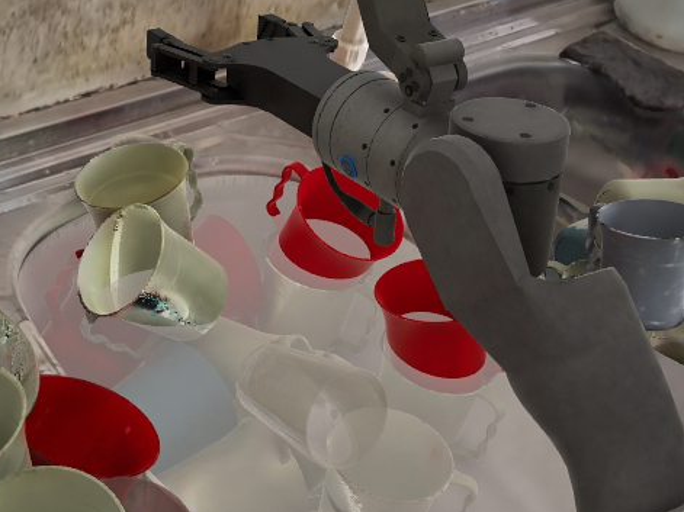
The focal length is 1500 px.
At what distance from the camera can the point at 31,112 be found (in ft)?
3.698

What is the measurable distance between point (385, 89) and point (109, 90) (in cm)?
44.6

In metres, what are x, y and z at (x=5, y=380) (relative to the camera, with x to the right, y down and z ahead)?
(-0.160, 0.059, 0.712)

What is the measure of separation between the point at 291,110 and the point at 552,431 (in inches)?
9.33

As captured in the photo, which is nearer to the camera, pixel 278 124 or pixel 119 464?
pixel 119 464

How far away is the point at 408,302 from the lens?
1.123 m

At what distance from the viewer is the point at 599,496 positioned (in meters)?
0.699

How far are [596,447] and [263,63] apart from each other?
0.293 m

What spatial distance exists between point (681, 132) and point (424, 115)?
0.767m

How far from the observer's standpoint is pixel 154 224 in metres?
1.062

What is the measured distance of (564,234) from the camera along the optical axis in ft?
4.369

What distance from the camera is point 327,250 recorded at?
110.9 cm

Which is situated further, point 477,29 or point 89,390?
point 477,29

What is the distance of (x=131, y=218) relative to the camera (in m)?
1.065

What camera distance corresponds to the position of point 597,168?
4.952 ft

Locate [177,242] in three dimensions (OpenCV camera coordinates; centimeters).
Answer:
(-11.4, -0.9, 104.1)

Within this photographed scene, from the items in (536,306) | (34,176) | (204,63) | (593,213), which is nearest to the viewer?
(536,306)
